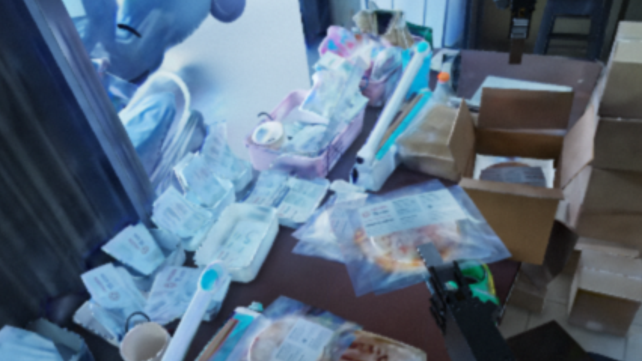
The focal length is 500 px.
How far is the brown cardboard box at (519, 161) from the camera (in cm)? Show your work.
Actual size: about 34.3 cm
Opposite edges: (515, 260), (523, 88)
Size in the image = sqrt((523 - 515)^2 + (260 - 88)^2) = 172 px
Depth = focal length * actual size / size in the image = 500 * 34.3 / 172 = 99.7 cm
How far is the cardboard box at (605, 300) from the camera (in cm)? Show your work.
Actual size: about 26.8 cm
Opposite edges: (600, 332), (614, 254)
Size in the image = sqrt((614 - 600)^2 + (332 - 254)^2) = 79 px
Depth = focal length * actual size / size in the image = 500 * 26.8 / 79 = 169.6 cm
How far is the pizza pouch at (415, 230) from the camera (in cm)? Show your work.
Actual size: about 19.6 cm
Opposite edges: (340, 251), (467, 216)
Size in the image = sqrt((467 - 340)^2 + (251 - 216)^2) = 132 px
Depth = focal length * actual size / size in the image = 500 * 19.6 / 132 = 74.2 cm
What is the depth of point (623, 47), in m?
1.338
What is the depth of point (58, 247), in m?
1.059
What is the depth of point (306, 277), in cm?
108.3
